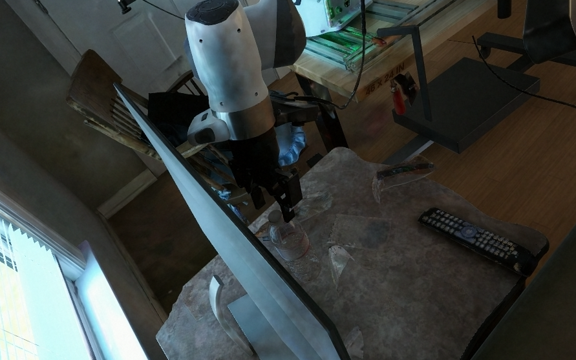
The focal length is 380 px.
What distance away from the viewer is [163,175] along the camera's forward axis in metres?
2.28

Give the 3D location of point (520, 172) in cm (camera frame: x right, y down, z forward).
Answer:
(87.4, -2.9, 143.6)

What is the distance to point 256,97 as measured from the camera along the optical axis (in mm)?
529

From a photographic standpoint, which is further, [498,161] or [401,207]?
[498,161]

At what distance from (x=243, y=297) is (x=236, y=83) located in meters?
0.49

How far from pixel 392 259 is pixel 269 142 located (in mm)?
370

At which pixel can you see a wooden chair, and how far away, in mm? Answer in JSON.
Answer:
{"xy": [94, 99], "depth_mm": 1198}

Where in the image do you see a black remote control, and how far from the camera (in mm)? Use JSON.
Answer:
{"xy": [487, 239], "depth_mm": 693}

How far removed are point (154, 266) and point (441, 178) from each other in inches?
52.47

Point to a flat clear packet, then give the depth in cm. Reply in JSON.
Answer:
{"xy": [367, 233], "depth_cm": 81.2}

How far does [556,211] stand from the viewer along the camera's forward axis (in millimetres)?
1285

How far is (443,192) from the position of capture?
82.7cm

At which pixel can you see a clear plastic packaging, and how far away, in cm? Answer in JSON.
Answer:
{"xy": [337, 265], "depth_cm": 71.6}

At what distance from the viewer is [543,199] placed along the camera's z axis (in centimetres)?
133.0

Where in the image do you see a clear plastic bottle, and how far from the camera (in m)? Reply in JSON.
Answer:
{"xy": [305, 261], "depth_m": 0.739}

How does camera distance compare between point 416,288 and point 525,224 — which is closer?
point 416,288

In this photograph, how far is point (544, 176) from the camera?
1.39 metres

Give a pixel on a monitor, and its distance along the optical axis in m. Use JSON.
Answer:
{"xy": [276, 309], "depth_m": 0.452}

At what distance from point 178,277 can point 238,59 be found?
1.39 m

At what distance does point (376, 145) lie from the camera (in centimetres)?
181.2

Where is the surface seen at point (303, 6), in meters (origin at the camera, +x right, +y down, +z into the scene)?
(0.041, -0.461, 1.024)

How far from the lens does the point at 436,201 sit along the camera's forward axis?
0.82 metres

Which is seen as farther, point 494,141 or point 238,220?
point 494,141
